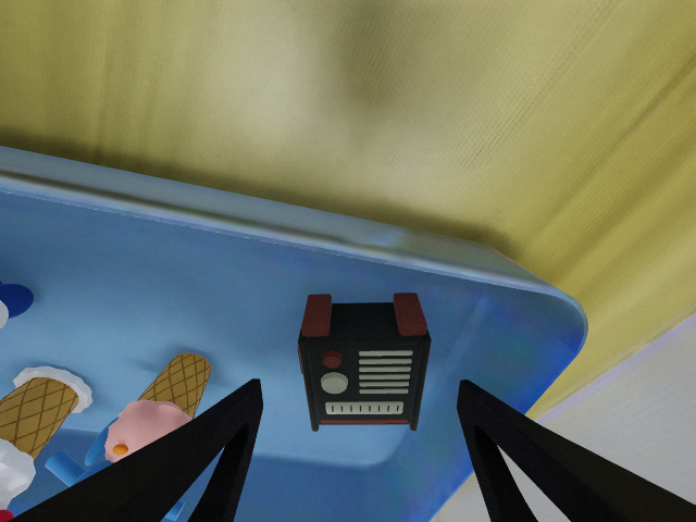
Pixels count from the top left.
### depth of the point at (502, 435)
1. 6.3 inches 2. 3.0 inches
2.

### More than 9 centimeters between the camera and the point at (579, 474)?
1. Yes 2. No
2.

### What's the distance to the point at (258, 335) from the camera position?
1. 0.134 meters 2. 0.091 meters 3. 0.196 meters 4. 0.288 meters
1.

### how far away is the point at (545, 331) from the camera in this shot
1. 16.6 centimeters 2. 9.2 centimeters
2.

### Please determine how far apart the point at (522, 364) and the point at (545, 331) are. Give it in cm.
1.6 centimeters

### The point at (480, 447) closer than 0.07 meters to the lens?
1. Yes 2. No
2.

